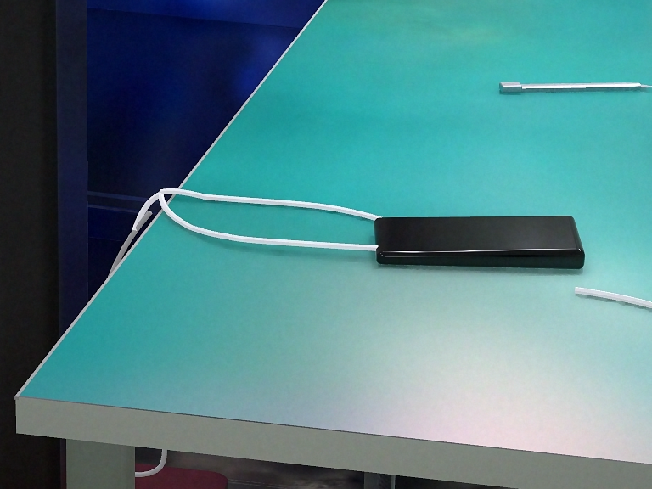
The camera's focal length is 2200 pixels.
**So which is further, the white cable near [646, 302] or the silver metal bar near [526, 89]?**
silver metal bar

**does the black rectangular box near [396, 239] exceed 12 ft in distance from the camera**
no

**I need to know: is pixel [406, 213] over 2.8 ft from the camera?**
yes

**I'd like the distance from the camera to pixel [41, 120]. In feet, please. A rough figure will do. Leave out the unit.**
8

